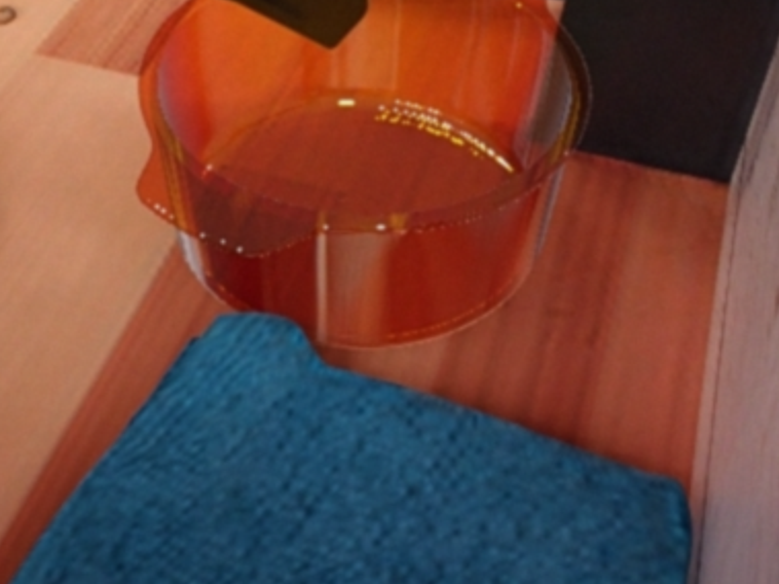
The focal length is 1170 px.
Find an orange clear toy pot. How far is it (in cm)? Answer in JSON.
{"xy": [366, 227], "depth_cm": 18.9}
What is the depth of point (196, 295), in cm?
23.1
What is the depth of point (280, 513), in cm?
18.4
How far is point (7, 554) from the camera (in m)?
0.190
